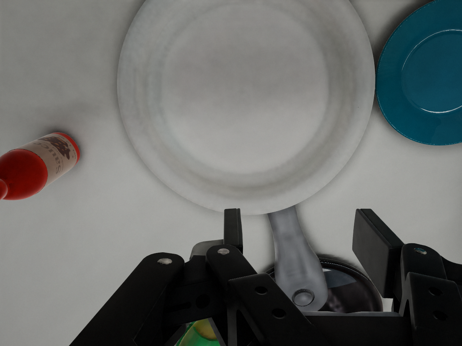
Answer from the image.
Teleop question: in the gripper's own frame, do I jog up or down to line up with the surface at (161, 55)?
In the gripper frame, pointing straight at the surface at (161, 55) requires the gripper to move up.
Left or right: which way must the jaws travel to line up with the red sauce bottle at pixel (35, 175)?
Left.
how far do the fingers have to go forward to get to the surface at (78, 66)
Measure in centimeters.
13 cm in the pointing direction.
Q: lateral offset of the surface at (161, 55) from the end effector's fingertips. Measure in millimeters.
81 mm left to line up with the surface at (161, 55).
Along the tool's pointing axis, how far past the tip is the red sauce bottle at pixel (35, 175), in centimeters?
About 6 cm along the axis.
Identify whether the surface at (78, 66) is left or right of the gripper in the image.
Going by the photo, left.
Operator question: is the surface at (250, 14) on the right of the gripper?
no
